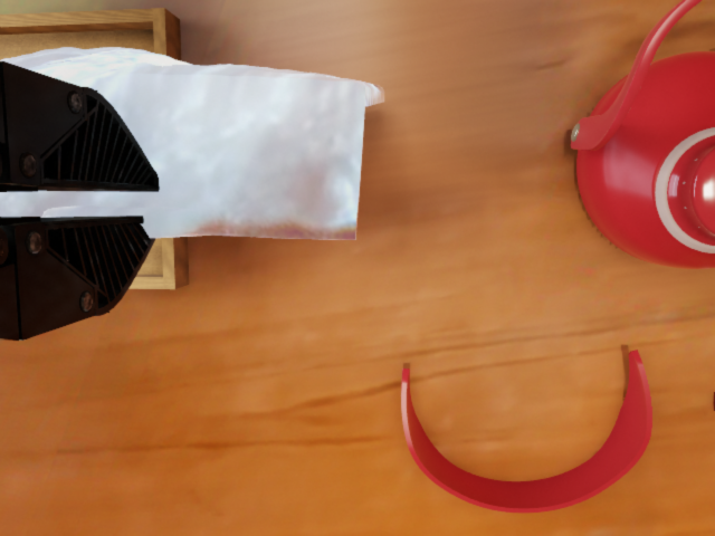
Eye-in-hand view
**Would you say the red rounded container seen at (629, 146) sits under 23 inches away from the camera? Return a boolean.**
true

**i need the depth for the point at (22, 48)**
roughly 16.5 inches

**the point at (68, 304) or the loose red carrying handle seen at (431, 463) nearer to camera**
the point at (68, 304)

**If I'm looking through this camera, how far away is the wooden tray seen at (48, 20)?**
roughly 15.7 inches

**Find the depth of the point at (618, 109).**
roughly 11.8 inches

